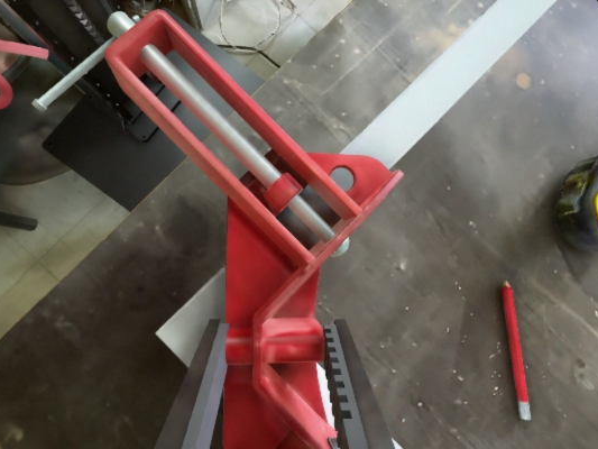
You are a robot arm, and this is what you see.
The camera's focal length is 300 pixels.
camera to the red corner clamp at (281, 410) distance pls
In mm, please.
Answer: ~87mm
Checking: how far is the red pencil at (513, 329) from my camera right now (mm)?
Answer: ~250mm
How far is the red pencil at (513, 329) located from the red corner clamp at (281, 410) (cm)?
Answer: ~24.1cm
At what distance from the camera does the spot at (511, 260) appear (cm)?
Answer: ~26.2cm
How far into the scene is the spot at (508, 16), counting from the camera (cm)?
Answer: ~13.3cm
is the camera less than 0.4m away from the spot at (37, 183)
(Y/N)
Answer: N
